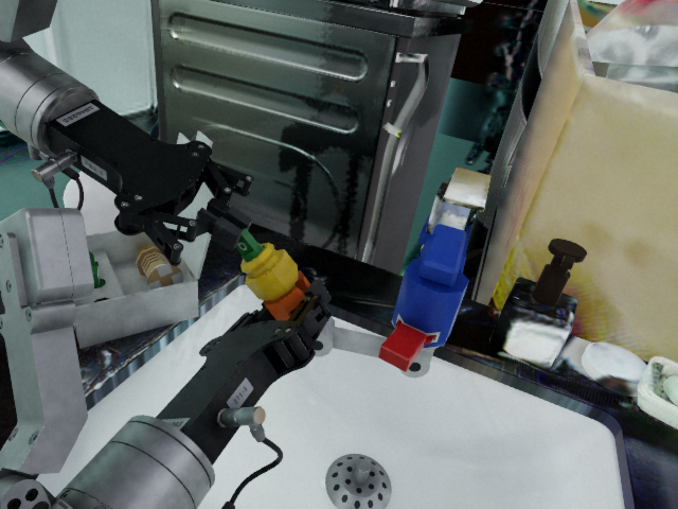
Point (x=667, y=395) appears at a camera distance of 444 mm.
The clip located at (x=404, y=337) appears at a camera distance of 316 mm.
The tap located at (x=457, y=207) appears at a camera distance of 459 mm.
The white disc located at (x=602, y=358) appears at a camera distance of 478 mm.
